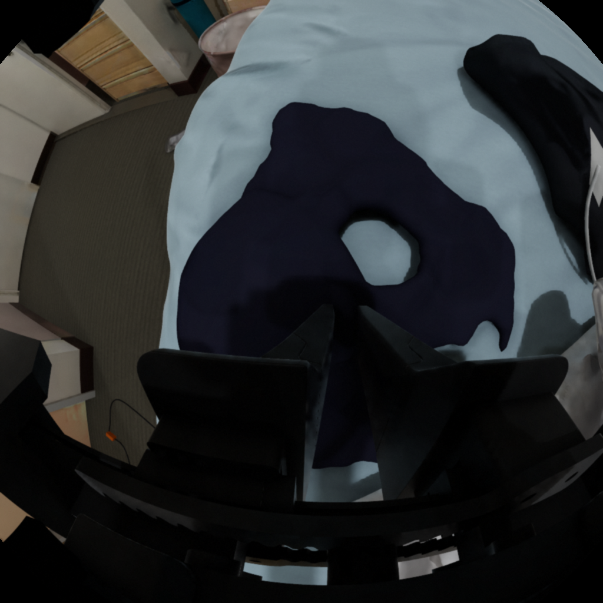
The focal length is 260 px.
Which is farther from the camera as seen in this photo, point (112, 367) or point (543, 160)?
point (112, 367)

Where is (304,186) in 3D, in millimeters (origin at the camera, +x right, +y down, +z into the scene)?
(2, -69, 148)

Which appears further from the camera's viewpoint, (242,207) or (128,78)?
(128,78)

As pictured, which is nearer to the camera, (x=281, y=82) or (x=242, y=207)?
(x=242, y=207)

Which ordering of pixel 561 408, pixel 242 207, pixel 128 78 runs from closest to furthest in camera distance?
pixel 561 408
pixel 242 207
pixel 128 78

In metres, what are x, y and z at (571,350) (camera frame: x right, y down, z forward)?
(0.194, 0.035, 0.116)

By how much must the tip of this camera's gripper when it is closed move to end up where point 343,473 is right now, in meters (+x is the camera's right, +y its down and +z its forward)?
(0.014, 0.119, 0.054)

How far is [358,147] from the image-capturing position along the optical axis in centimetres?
14.3

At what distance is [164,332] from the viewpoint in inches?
8.16

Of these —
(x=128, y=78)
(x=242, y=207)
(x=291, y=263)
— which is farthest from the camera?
(x=128, y=78)

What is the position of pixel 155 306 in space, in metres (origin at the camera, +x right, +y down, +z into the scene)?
(-0.669, 0.023, 1.088)

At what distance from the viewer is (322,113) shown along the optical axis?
0.517ft

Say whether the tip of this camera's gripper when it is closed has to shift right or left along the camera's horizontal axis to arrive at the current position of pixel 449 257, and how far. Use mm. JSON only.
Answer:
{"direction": "right", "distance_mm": 71}

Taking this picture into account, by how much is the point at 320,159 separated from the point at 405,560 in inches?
7.38

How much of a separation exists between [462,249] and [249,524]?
166mm

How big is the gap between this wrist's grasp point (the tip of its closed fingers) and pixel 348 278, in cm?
2.3

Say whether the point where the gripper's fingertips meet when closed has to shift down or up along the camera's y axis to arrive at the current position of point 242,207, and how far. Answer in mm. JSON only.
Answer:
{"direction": "up", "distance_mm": 61}

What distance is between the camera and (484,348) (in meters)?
0.150

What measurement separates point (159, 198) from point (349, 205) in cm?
128.0

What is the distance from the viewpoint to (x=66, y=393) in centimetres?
96.0

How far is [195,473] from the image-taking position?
1.42 inches

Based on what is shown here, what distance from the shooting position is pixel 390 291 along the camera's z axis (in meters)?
0.130

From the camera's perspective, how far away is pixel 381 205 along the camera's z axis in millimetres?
142

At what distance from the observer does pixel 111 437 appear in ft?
3.659

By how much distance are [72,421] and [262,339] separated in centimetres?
179.6

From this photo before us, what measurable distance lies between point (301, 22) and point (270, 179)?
0.733ft

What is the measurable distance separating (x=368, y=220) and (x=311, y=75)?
0.147 m
